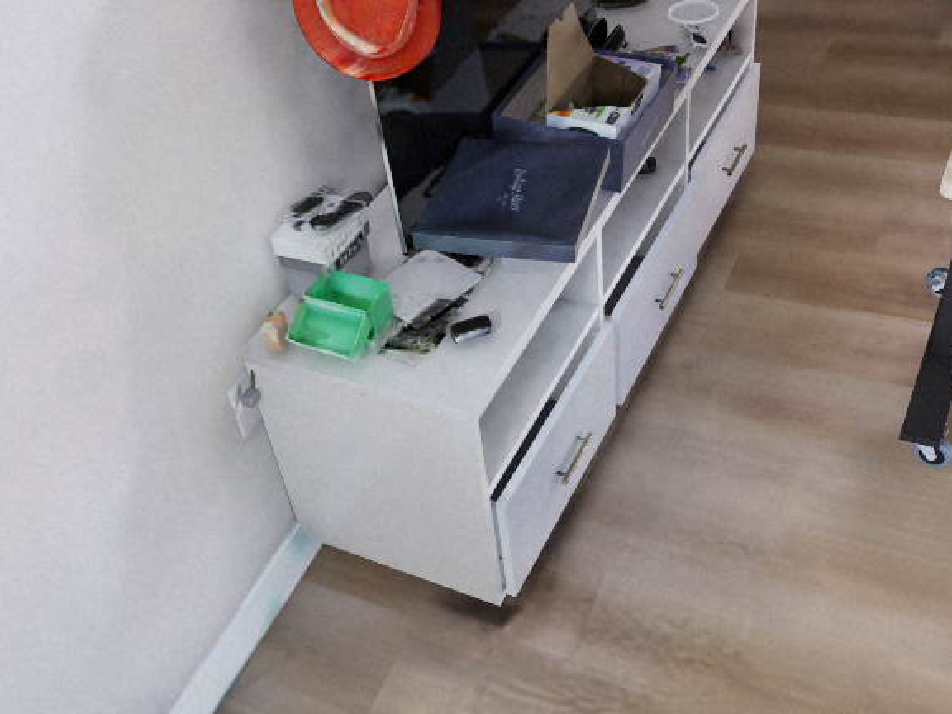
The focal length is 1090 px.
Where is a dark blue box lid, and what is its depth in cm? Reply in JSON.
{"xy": [534, 195], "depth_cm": 184.7}
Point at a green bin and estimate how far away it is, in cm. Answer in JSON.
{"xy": [334, 316], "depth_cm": 184.5}
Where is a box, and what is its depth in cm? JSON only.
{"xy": [342, 242], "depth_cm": 189.3}
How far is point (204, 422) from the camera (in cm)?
185.1
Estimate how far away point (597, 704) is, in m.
1.936
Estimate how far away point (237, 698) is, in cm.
206.6
